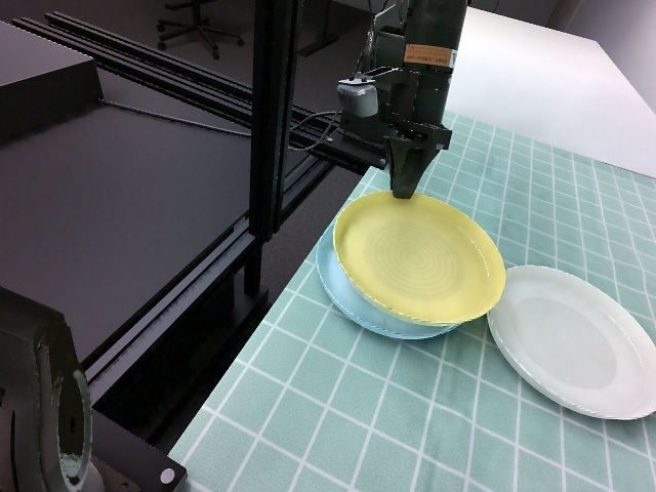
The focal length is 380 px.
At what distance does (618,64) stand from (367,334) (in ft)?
6.704

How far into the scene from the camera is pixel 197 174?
559 millimetres

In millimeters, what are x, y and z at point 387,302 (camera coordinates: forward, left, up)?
(367, -58, -55)

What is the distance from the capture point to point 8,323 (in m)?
0.131

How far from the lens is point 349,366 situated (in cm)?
35.5

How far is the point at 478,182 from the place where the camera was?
2.055ft

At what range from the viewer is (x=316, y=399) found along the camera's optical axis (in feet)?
1.076

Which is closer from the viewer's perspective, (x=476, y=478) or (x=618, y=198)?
(x=476, y=478)

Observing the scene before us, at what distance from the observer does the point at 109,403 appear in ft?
1.132

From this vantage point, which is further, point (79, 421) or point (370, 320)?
point (370, 320)

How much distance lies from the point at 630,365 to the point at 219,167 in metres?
0.573

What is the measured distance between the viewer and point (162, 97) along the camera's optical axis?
70.3 cm

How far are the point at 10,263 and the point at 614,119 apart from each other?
1.238 metres

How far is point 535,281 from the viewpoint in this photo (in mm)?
473

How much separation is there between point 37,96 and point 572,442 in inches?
30.99

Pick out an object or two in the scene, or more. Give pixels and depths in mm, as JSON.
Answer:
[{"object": "white plate", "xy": [610, 349], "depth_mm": 417}, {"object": "yellow plate", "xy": [443, 268], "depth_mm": 410}]

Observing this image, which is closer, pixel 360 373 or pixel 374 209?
pixel 360 373

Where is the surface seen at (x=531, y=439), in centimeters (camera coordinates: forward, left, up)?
(33.5, -17.9, -17.0)
